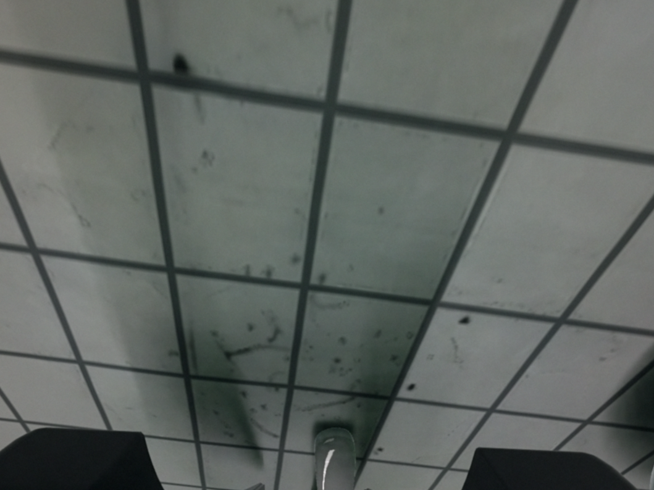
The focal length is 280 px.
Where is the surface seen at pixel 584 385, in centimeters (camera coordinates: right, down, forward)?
(9.2, 5.1, 10.2)

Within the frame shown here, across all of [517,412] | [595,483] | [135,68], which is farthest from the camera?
[517,412]

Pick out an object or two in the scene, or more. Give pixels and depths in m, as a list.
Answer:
- white spoon [338,445]: 0.109 m

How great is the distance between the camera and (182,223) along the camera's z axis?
0.073m

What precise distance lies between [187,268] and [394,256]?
59 mm

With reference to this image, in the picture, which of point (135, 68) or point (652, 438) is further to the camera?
point (652, 438)

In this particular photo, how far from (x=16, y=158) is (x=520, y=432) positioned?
0.624ft

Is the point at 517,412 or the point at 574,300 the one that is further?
the point at 517,412

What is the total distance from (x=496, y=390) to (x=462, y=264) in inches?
2.37

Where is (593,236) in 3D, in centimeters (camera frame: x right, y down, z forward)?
(6.8, -0.2, 7.5)

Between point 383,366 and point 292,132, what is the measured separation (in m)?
0.081

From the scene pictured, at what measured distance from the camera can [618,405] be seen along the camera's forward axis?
0.107 meters

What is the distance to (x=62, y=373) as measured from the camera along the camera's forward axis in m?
0.101

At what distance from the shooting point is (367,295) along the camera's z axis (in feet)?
0.277

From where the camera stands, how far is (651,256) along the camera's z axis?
7.7 cm

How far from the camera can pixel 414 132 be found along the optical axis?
0.064m

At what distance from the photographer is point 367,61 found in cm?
5.8

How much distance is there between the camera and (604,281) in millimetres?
81
